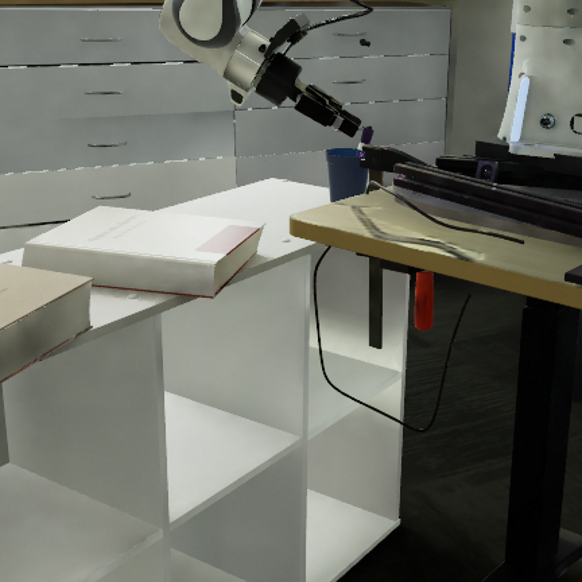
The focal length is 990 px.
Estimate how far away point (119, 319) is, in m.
1.090
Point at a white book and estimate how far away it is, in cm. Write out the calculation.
Position in the image: (174, 257)
Opposite edges: (31, 239), (247, 261)
Span in pixels = sqrt((247 - 31)^2 + (261 - 239)^2) = 217 px
Real span: about 26.5 cm
Depth = focal length * real span / span in pixels = 990 * 26.5 / 217 = 120.9 cm
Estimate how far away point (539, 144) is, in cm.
114.2
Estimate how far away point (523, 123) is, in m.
1.150
